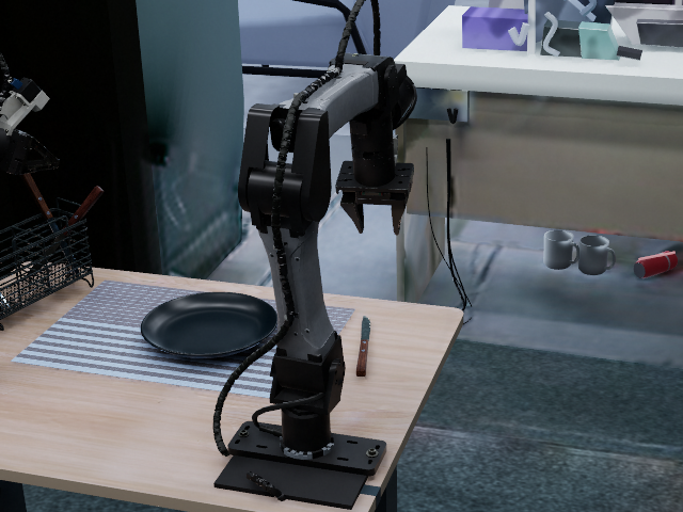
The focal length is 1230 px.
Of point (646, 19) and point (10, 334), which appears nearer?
point (10, 334)

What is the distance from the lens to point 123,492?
1.538 m

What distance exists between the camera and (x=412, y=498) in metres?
2.633

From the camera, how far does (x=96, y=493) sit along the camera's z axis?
5.094 feet

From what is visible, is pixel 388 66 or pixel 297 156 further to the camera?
pixel 388 66

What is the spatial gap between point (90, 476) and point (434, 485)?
124.6 centimetres

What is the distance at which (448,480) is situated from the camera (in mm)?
2691

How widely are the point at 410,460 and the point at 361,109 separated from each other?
1.404 m

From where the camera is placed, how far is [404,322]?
1931mm

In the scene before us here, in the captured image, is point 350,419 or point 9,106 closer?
point 350,419

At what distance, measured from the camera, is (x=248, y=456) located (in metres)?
1.581

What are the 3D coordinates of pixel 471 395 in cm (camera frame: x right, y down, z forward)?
(31.9, 34.3, 302.1)

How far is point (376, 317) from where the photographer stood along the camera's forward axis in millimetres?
1950

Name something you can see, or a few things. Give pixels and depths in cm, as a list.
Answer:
- black wire cutlery basket [16,271]: 192.6 cm
- knife [361,370]: 177.2 cm
- black plate [253,316]: 193.2 cm

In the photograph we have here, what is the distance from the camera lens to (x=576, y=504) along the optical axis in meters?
2.599

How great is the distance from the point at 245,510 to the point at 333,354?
21.9cm

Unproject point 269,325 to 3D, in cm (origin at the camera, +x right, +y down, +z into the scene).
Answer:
(-11.1, 10.7, 188.6)

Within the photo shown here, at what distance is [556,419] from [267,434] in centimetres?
143.7
